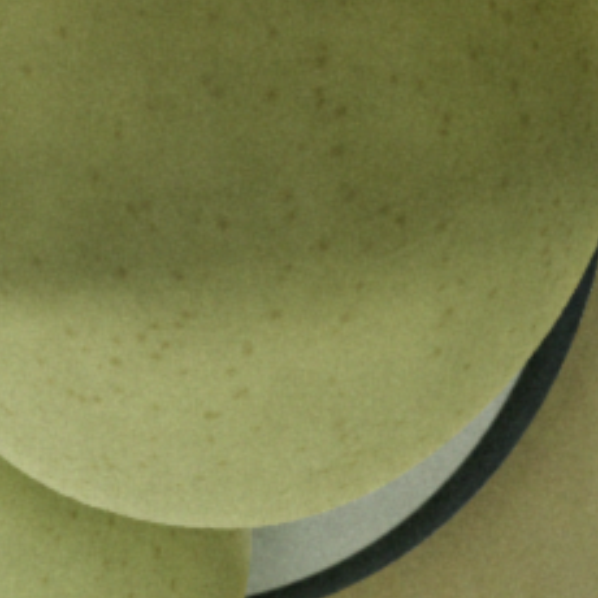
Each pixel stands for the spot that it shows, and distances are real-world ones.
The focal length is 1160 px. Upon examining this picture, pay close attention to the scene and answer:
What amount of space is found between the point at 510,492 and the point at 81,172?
0.117 m

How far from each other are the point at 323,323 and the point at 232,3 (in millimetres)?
23

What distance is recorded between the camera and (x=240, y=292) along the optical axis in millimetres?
80

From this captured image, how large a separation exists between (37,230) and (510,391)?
0.276 ft

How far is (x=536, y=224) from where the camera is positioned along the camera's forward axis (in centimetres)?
8.9

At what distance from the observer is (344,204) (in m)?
0.079

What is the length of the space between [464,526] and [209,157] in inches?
4.76

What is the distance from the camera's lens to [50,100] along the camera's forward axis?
76mm

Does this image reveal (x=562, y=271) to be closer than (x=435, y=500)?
Yes

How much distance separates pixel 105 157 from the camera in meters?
0.076

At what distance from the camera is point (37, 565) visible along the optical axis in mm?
121

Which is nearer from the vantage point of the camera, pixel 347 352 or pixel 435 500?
pixel 347 352

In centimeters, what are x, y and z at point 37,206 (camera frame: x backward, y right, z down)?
(-7.9, -1.8, -0.6)

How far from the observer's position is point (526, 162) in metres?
0.085

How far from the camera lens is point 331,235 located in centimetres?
7.9

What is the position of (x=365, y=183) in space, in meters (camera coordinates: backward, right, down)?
(-0.079, 0.004, -0.008)
